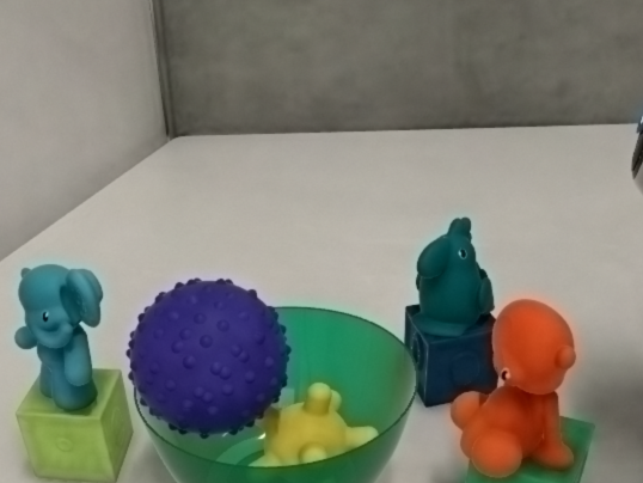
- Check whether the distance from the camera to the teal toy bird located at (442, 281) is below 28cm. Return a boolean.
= False
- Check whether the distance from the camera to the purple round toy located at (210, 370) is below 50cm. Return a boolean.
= True
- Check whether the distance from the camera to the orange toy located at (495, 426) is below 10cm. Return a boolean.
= False
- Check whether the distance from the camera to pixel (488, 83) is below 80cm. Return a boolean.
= False
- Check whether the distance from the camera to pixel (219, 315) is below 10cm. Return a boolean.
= False
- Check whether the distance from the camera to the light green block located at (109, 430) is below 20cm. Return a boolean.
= False
